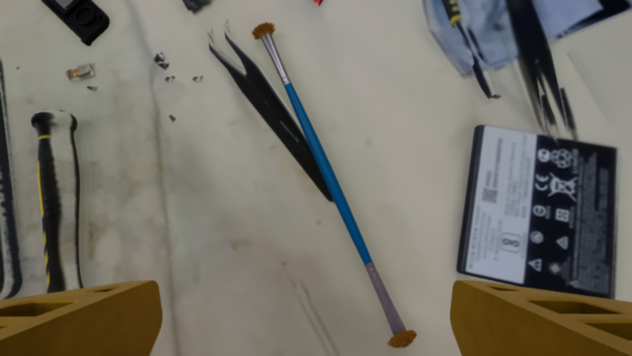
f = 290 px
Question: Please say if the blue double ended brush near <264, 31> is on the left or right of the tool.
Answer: Left

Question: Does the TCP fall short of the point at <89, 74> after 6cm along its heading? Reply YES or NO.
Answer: YES

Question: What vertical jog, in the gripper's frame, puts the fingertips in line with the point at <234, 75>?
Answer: 6.7cm up

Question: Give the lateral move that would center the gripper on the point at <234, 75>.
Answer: 4.2cm to the left

